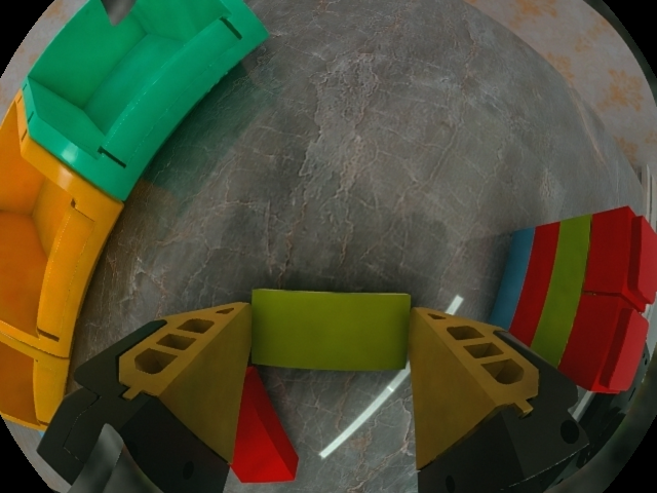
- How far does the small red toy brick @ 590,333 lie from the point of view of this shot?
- 4.9 centimeters
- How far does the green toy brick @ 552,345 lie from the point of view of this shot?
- 6.5 centimeters
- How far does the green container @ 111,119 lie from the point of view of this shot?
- 13.0 centimeters
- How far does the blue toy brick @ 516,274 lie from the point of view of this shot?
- 10.5 centimeters
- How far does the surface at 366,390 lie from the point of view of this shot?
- 11.5 centimeters
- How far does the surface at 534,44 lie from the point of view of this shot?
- 15.5 centimeters
